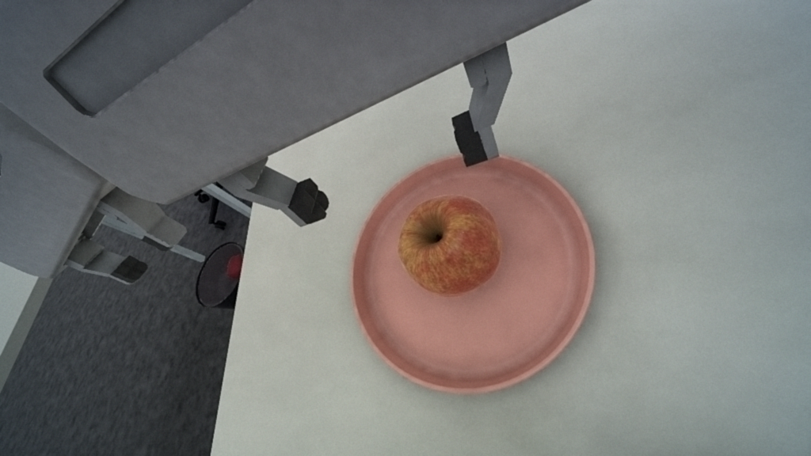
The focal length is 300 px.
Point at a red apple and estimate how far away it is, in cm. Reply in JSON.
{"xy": [444, 232], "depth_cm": 19.9}
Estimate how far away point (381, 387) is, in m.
0.250
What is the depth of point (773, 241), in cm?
18.2
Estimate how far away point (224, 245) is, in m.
1.252
